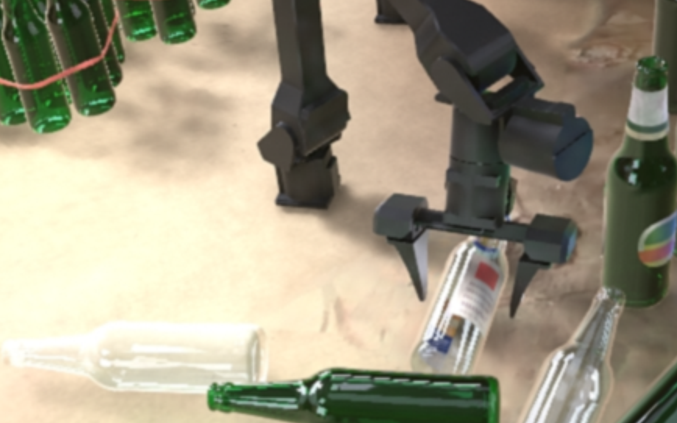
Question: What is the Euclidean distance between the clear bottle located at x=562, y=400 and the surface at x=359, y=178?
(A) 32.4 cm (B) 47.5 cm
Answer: B

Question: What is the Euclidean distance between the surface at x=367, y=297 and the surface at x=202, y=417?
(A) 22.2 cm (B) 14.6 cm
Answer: A

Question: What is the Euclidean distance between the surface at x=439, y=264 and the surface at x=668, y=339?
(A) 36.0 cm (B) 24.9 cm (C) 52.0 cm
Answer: B

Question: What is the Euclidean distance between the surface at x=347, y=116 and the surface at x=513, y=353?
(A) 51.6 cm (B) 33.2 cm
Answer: B

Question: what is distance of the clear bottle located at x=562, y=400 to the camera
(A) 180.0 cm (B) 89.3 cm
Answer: B

